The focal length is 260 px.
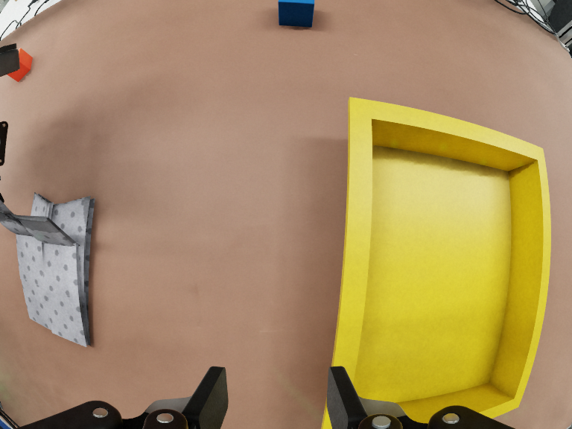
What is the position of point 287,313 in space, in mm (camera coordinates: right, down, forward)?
(1, 113, 282)

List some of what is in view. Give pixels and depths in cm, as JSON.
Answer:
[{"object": "grey spotted cloth", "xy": [65, 288], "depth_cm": 25.8}]

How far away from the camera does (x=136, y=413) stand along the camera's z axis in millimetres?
262

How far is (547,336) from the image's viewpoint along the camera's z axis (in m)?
0.268

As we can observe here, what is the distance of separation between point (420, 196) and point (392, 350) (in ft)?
0.631

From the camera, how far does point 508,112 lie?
31.3 cm

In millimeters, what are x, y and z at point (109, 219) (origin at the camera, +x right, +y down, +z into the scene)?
(-235, 6, 294)

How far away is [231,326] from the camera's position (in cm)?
28.0

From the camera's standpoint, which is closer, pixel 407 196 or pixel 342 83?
pixel 407 196

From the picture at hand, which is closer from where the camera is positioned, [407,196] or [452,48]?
[407,196]

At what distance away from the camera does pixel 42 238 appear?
243 mm

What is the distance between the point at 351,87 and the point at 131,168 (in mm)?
312

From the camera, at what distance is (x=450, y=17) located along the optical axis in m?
0.336

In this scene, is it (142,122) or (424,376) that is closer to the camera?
(424,376)

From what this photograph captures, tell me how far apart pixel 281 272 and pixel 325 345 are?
10.3cm

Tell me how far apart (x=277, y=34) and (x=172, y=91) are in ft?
0.572

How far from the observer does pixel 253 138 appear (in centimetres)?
30.5

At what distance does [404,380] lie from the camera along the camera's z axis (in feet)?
0.872
